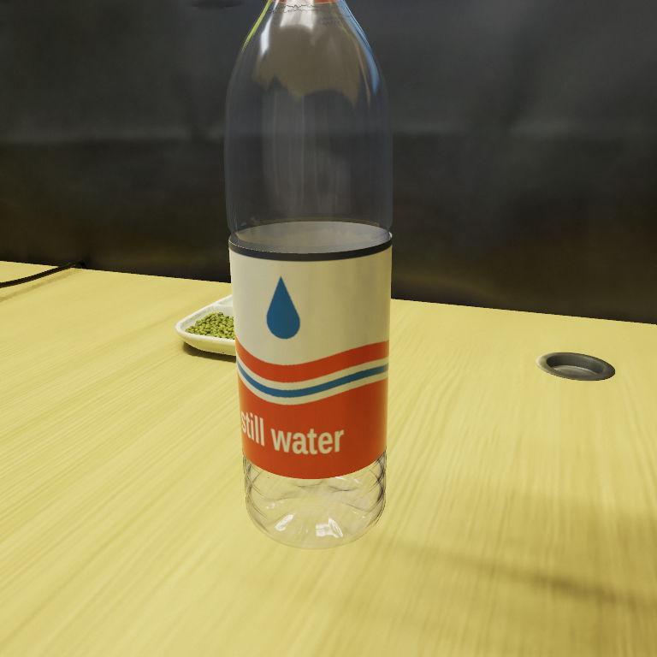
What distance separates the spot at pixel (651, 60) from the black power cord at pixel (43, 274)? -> 69.7 centimeters.
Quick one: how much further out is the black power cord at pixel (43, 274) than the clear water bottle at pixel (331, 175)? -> 56.6 centimeters.
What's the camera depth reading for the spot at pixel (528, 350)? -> 54.3 centimeters.
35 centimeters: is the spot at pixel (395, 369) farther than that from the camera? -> Yes.
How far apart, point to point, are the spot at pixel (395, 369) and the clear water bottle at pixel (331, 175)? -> 31.9 centimeters.
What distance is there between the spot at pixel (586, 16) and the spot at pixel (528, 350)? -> 30.3 centimeters.
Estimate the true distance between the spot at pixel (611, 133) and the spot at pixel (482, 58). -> 14.0 centimeters.
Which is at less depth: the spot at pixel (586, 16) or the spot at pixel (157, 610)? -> The spot at pixel (157, 610).
